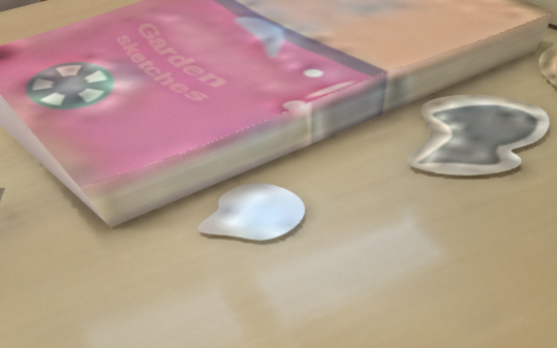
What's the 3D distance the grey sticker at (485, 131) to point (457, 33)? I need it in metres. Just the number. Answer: 0.064
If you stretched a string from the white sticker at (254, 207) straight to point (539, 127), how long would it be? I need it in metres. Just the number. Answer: 0.121
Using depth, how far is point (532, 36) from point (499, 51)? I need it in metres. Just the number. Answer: 0.021
